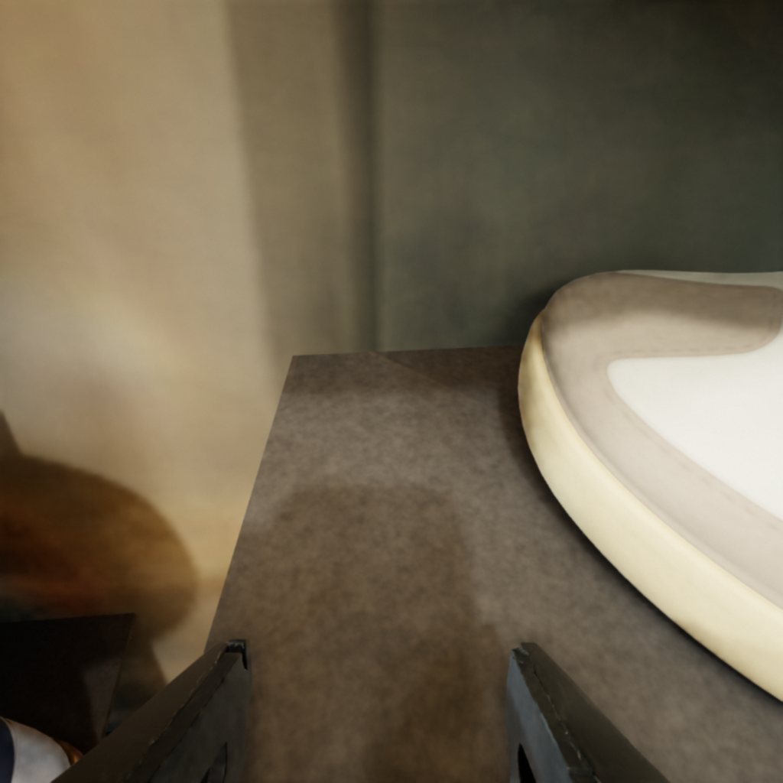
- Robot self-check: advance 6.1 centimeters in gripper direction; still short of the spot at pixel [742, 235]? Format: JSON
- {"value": true}
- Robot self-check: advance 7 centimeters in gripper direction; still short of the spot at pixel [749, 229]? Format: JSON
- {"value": true}
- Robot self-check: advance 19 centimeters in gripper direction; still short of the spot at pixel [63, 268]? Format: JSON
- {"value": false}
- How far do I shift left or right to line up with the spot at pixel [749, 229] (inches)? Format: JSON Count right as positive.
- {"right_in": 4.1}
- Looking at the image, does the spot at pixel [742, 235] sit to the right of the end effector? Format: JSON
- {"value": true}
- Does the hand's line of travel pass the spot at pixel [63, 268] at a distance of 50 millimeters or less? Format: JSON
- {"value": false}
